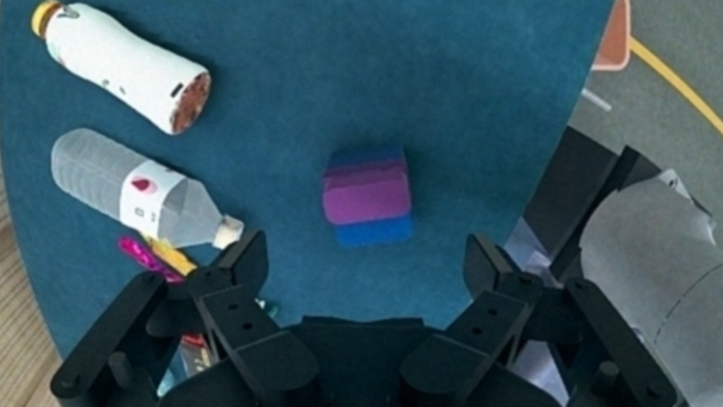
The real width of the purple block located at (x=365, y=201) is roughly 6.3 cm.
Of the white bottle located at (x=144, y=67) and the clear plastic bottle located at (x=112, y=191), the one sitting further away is the clear plastic bottle.
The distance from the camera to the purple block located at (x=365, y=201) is 25.1 cm.
